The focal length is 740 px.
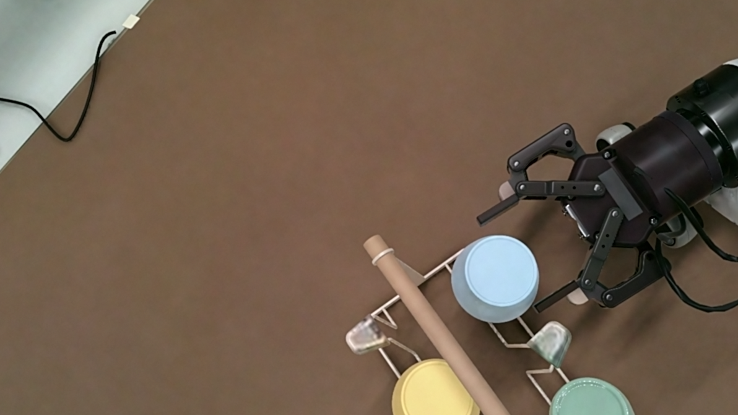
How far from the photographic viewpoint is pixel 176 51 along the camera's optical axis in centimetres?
83.7

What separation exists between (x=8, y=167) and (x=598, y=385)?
0.679 m

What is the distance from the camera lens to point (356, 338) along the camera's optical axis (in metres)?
0.562

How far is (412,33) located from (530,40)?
123mm

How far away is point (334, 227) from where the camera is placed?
749 millimetres

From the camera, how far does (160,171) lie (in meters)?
0.804

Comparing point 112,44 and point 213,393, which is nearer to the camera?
point 213,393

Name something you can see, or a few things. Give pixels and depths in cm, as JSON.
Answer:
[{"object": "light blue cup", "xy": [492, 266], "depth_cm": 55.1}, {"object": "white wire cup rack", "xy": [363, 342], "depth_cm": 56.1}]

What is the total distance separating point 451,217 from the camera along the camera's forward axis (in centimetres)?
72.8

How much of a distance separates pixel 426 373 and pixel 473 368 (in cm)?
5.2

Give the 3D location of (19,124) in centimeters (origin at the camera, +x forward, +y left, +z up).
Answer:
(86.5, 41.0, 9.7)

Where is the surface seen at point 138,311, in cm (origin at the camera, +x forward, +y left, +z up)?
(77.0, 24.1, -10.9)

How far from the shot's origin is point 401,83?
773 mm

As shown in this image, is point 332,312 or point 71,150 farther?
point 71,150

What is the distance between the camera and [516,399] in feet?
2.212

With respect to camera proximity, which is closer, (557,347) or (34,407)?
(557,347)

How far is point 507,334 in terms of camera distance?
69.0 cm

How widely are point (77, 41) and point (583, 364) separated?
2.208ft
